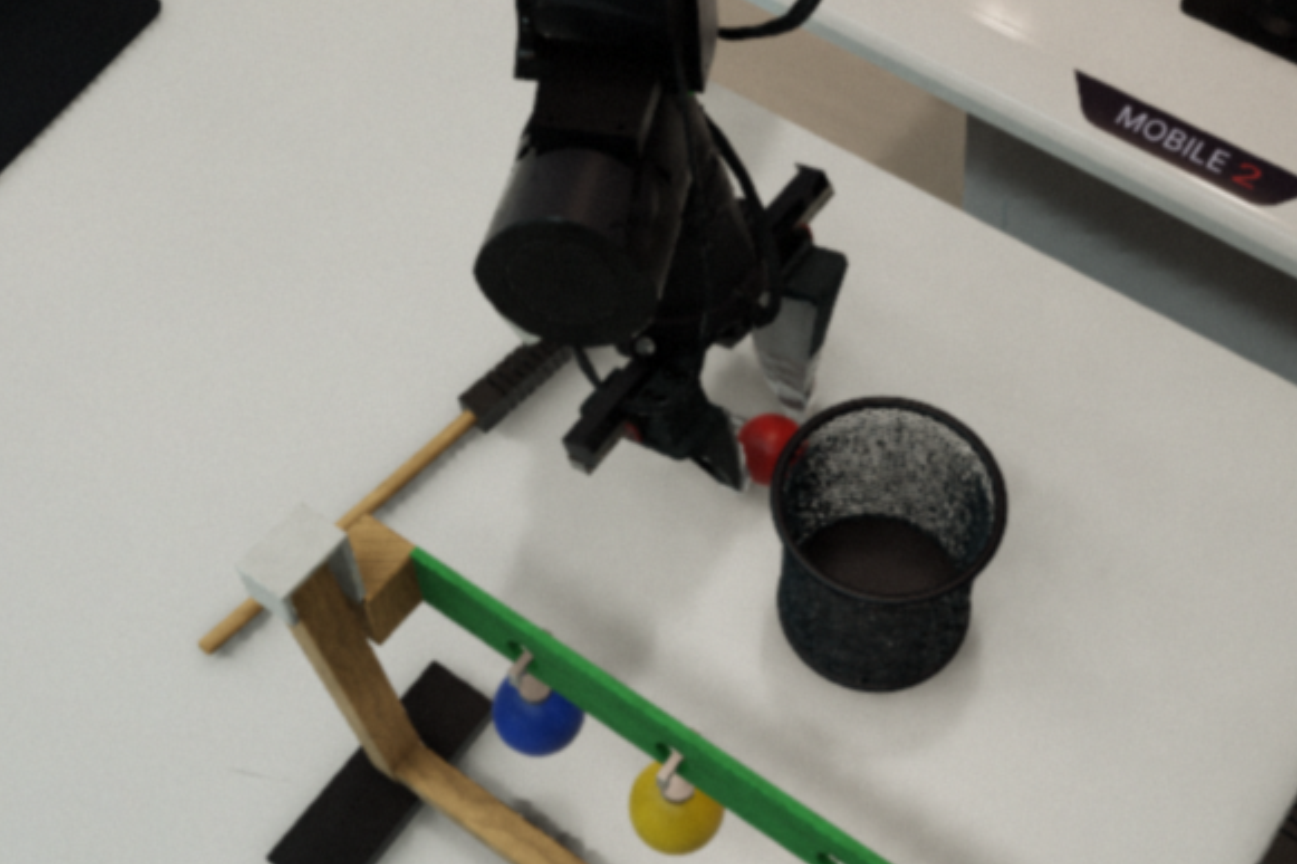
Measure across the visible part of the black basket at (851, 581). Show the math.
Real size: about 8.2 cm
Edges: (781, 543), (999, 543)
Size in the image = 999 - 781 = 218 px
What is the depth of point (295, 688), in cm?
63.5
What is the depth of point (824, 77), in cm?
186.4
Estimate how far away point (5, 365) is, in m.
0.727
